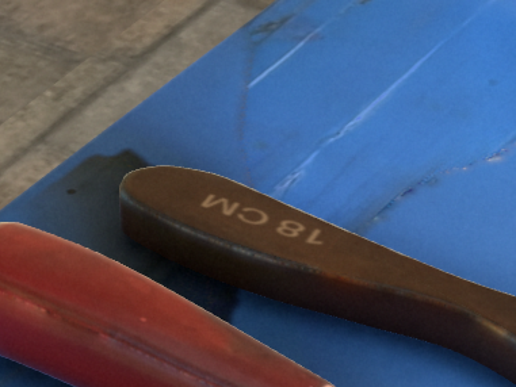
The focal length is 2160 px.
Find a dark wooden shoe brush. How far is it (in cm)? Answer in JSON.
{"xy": [306, 264], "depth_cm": 54.2}
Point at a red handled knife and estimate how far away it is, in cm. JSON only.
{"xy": [127, 324], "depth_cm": 50.8}
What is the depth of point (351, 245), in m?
0.547
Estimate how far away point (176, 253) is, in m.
0.564
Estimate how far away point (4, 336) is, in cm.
52.4
